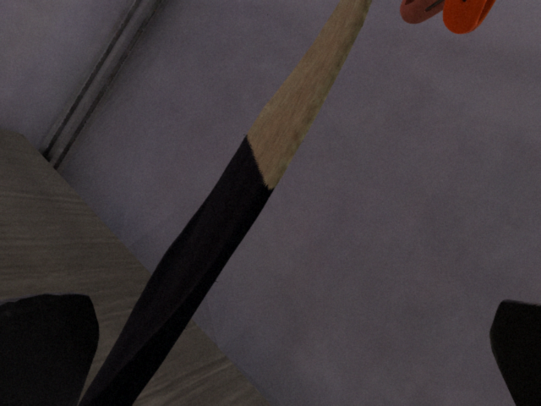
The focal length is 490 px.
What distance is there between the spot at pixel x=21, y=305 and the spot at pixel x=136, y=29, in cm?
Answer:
Around 61.6 cm, point to point.
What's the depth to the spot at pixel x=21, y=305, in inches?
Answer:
Maybe 2.9 in.
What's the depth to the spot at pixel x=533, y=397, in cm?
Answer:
Roughly 8.8 cm.
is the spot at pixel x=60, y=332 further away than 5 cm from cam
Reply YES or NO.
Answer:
YES.
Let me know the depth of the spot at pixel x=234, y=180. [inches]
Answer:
It's about 5.6 in away.
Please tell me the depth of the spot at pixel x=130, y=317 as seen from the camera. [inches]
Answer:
Roughly 6.8 in from the viewpoint.
